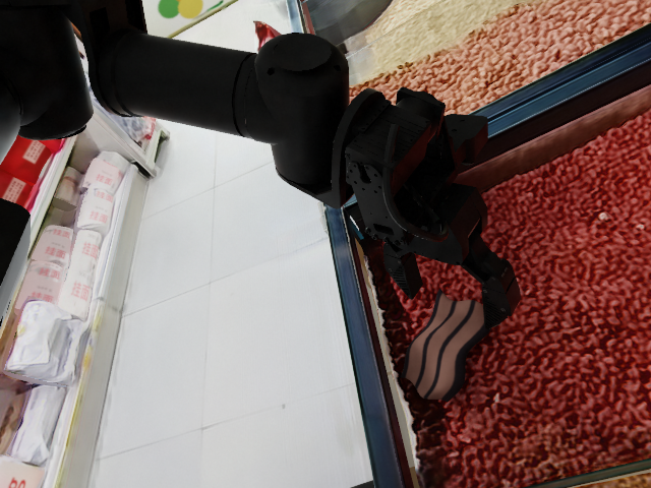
Say which is more distant from the camera: the point at (402,116) or the wavy striped strip at pixel (452,334).
Answer:
The wavy striped strip at pixel (452,334)
How far is the point at (402,252) from where the picture was taken?
Answer:
About 18.7 inches
Check whether the distance from the camera to the point at (587,184) exceeds 9.9 inches. (yes/no)
Answer:
Yes
How far does the point at (536,260) lie from the point of view of this shot?
Answer:
About 22.0 inches
I'd like the distance from the camera to the point at (55,89).
Answer:
About 15.2 inches
How far does the camera sit from the point at (306,36)?
Answer:
About 13.8 inches
How far is it from the wavy striped strip at pixel (452,334) over to the point at (306,36)?
Answer:
About 14.4 inches
